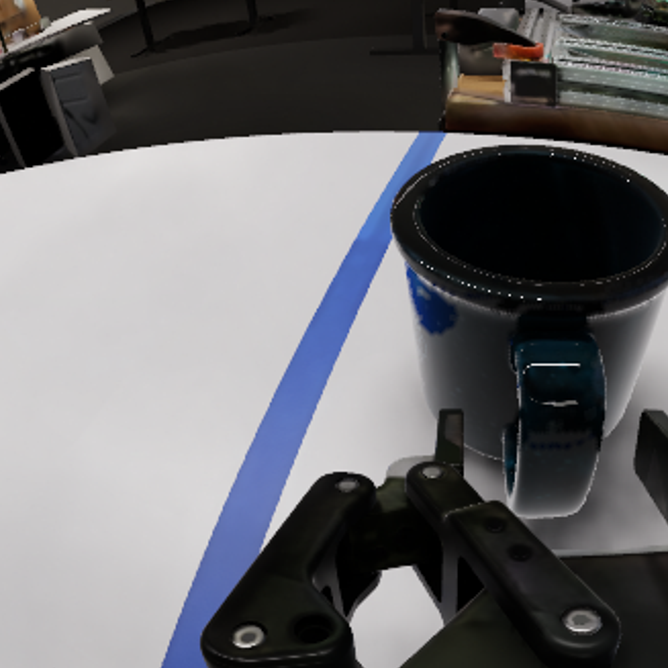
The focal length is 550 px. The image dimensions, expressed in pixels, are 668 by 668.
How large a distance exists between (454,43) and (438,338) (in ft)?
1.205

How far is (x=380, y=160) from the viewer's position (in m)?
0.419

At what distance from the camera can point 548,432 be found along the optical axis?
0.448 ft

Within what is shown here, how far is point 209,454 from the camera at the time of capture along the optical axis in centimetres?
24.2

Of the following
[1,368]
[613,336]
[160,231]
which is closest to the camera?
[613,336]

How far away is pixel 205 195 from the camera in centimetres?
43.1

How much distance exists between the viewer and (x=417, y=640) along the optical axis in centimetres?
16.5

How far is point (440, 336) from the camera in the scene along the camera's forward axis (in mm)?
181

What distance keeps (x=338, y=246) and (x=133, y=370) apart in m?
0.143

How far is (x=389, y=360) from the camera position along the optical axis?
0.858 ft

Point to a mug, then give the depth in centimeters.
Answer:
(546, 303), 14.0 centimeters

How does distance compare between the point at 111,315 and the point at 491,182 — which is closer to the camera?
the point at 491,182

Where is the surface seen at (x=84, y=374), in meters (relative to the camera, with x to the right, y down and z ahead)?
(-0.148, 0.020, 0.302)

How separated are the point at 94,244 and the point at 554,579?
0.427m

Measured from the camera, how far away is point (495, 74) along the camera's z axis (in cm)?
47.1

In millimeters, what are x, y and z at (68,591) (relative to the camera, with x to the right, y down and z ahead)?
(-122, 105, 204)

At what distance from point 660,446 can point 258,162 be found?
0.404m

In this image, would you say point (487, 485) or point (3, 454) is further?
point (3, 454)
